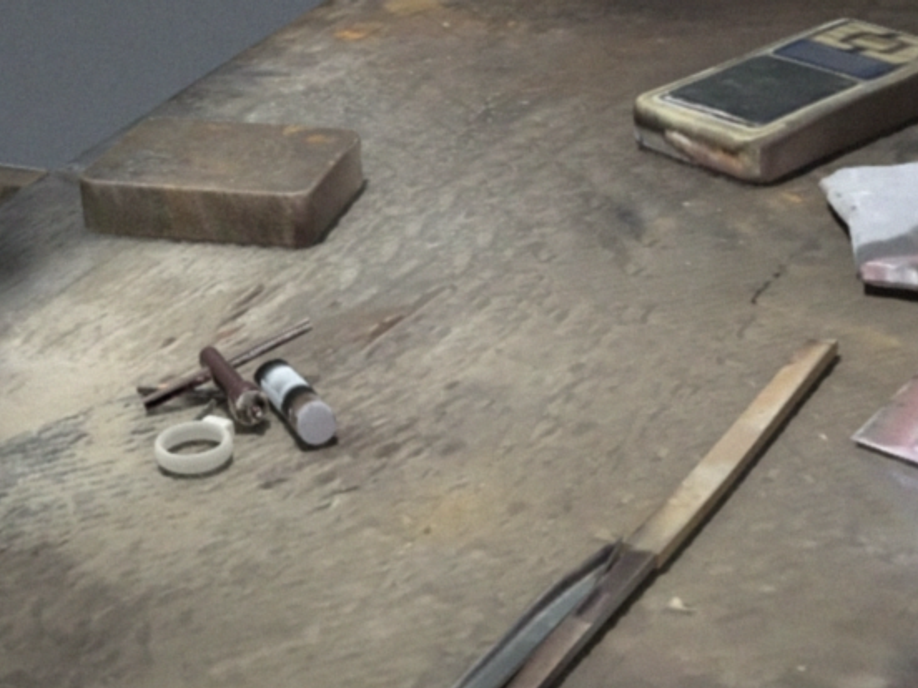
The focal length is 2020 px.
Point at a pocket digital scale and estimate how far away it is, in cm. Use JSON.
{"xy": [785, 107], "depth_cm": 71.5}
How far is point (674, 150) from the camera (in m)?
0.728
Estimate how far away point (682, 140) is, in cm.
72.3
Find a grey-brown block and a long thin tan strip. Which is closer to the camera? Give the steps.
Grey-brown block: pixel (231, 175), depth: about 68.9 cm
Long thin tan strip: pixel (710, 471), depth: about 53.6 cm
Depths: 53.6 < 68.9
Closer: long thin tan strip
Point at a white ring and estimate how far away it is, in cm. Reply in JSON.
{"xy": [178, 434], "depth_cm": 57.0}
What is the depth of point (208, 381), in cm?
59.2
